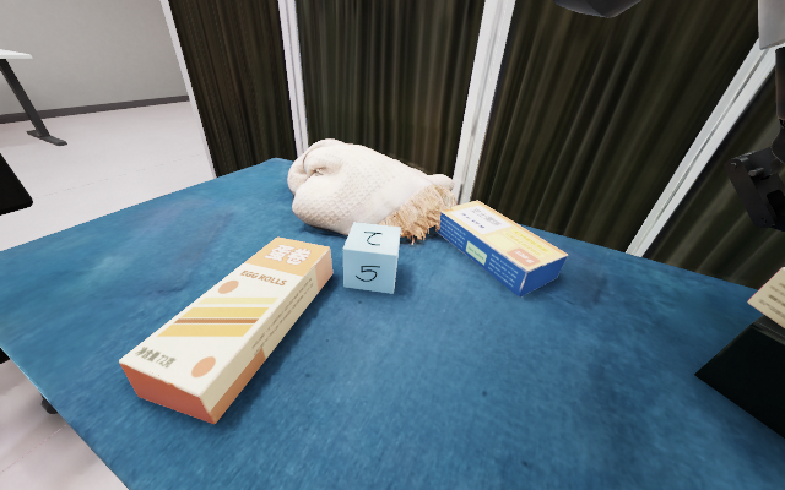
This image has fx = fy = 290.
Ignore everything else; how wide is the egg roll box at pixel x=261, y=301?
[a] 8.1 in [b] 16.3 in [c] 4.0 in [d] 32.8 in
[c]
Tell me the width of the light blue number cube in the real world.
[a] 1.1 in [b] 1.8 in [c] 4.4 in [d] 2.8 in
[d]
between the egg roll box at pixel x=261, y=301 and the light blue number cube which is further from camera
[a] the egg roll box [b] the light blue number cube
[b]
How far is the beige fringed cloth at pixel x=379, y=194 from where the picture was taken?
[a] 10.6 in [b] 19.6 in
[b]
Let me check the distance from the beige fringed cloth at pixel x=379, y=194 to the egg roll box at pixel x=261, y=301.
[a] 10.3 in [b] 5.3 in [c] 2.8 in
[a]
